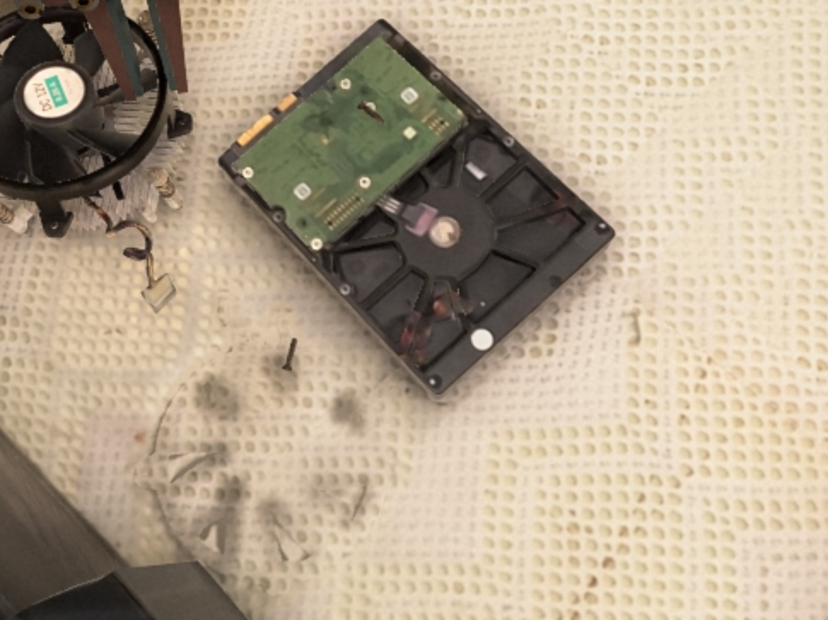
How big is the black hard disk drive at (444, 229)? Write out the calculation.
True size ≈ 14.4 cm
Opposite edges: (306, 82), (529, 320)
Apparent size = √((529 − 306)² + (320 − 82)²) = 326 px
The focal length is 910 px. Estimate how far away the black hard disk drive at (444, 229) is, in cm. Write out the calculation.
Distance from the camera = focal length × true size / apparent size = 910 × 14.4 / 326 = 40.2 cm
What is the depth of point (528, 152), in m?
0.387
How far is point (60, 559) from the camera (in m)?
0.341
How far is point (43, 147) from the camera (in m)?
0.382
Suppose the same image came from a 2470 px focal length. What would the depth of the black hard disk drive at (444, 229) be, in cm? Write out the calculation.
Distance from the camera = focal length × true size / apparent size = 2470 × 14.4 / 326 = 109.1 cm
